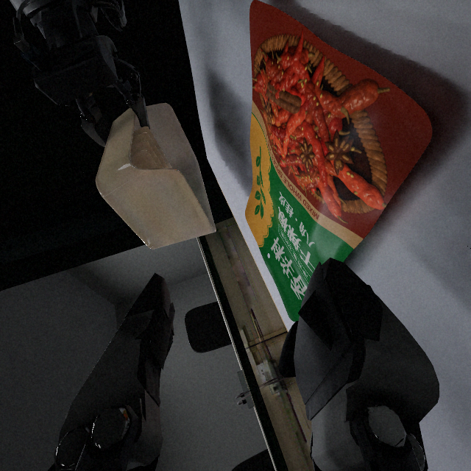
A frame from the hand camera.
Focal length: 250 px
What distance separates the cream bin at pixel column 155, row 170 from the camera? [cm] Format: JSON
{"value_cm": 26.4}
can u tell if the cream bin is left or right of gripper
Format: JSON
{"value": "left"}
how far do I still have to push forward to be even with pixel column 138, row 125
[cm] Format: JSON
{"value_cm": 38.4}
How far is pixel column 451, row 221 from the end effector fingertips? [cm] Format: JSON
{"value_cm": 9.2}
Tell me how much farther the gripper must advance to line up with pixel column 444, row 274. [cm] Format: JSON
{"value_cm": 0.6}
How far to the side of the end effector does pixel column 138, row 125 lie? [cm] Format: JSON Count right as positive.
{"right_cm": -16.8}
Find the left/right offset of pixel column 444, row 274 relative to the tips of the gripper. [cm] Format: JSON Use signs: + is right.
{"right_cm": 9.4}
